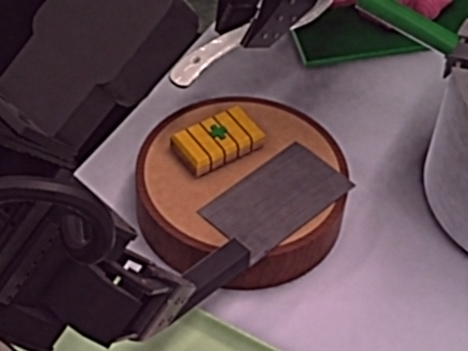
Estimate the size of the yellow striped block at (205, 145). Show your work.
Physical size ≈ 5.4 cm
Endpoints: (180, 158), (253, 123)
Size in pixels = √((253 − 180)² + (158 − 123)²) = 81 px
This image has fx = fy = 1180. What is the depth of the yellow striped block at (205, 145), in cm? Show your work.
Distance = focal length × physical size / size in pixels = 1180 × 5.4 / 81 = 78.7 cm
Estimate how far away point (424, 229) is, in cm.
79.3
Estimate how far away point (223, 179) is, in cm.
76.5
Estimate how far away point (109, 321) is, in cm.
51.1
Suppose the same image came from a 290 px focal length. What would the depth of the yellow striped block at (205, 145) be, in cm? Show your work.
Distance = focal length × physical size / size in pixels = 290 × 5.4 / 81 = 19.3 cm
